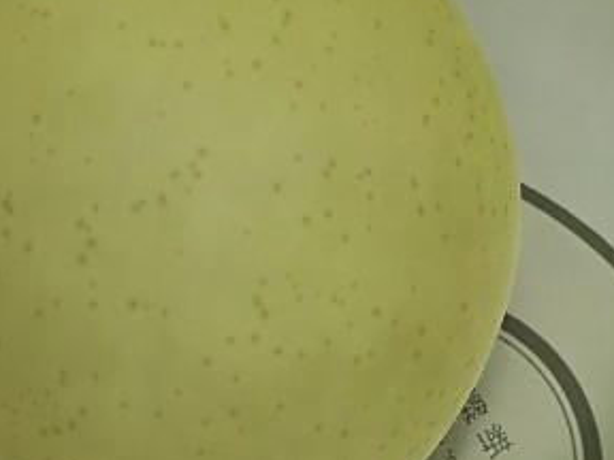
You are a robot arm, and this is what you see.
From the lens, the yellow pear at [158, 28] is about 10.3cm away.
Seen from the camera, the spot at [401, 301] lies at a depth of 10.8cm.
The spot at [60, 116] lies at roughly 10.1cm from the camera.
The estimated depth of the spot at [207, 343] from the camera is 10.2cm.
The spot at [165, 52] has a depth from the camera of 10.2cm.
